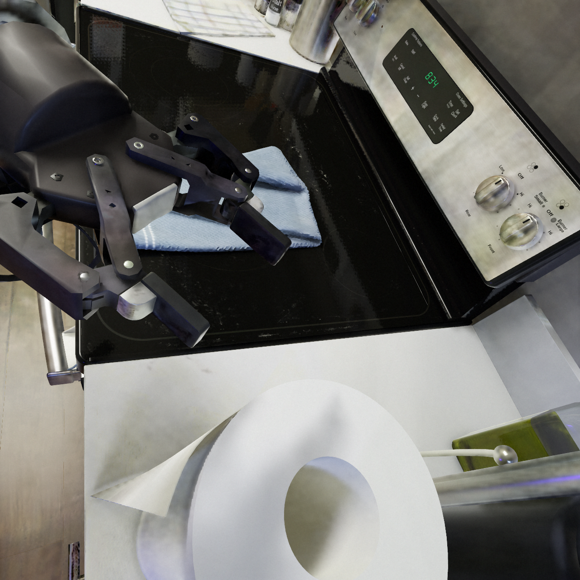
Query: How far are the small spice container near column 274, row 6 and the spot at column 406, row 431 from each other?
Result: 109.5 centimetres
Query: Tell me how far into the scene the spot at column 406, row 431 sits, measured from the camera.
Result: 49.9 centimetres
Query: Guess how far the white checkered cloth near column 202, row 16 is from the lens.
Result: 87.9 centimetres
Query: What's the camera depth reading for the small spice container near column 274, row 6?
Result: 98.9 centimetres
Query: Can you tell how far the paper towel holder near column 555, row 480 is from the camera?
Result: 21.3 centimetres
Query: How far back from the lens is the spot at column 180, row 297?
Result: 17.1 centimetres
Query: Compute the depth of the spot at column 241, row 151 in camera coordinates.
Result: 68.2 centimetres
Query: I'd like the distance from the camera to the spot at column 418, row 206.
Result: 72.2 centimetres
